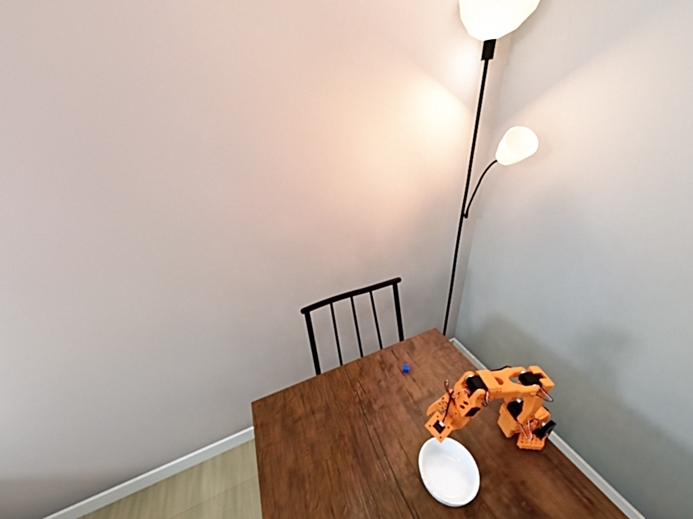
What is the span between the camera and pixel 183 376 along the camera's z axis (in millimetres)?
1116

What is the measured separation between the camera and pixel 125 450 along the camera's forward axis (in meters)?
1.172

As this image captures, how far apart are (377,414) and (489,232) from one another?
3.426 feet

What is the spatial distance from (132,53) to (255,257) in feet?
2.124

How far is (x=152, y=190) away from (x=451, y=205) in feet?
3.980

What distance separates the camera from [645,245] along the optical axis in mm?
814

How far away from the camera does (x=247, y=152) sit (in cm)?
83.7

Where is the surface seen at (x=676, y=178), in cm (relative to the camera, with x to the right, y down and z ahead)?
(91.7, -22.5, 72.2)

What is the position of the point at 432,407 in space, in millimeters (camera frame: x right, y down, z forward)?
(210, 363, 638)

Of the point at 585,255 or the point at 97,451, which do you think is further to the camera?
the point at 97,451

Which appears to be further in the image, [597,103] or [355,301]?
[355,301]

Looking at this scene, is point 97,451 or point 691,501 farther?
point 97,451

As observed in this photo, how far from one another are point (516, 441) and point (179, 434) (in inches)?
56.03

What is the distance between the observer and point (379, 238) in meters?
1.202

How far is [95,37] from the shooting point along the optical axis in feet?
2.002

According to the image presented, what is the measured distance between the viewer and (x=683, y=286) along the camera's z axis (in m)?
0.762

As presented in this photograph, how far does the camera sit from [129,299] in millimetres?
896
